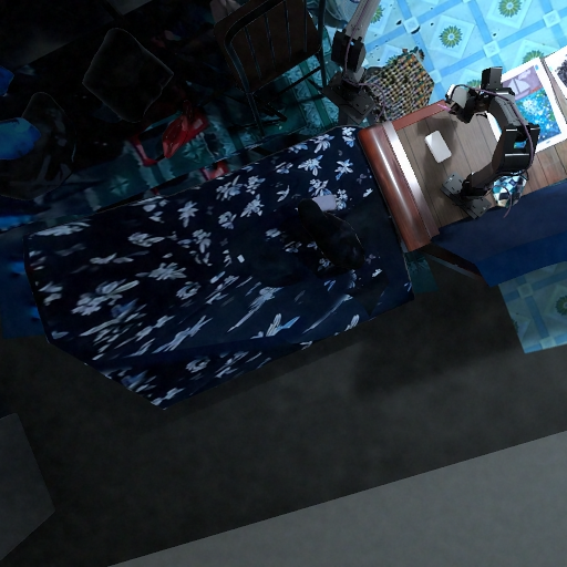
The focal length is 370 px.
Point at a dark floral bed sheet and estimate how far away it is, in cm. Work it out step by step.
Pixel: (246, 254)
Endpoints: (46, 338), (391, 219)
Apparent size = sqrt((391 - 46)^2 + (338 - 219)^2) = 365 px
Physical size ≈ 167.0 cm
Distance = focal length * physical size / apparent size = 370 * 167.0 / 365 = 169.3 cm
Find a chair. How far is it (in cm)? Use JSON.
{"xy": [275, 41], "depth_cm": 143.4}
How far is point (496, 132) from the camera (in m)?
1.476
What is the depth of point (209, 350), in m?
1.652
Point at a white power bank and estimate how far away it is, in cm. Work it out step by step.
Pixel: (434, 145)
Endpoints: (431, 134), (444, 159)
Apparent size = sqrt((444 - 431)^2 + (159 - 134)^2) = 28 px
Physical size ≈ 11.6 cm
Distance = focal length * physical size / apparent size = 370 * 11.6 / 28 = 153.3 cm
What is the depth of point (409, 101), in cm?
177.6
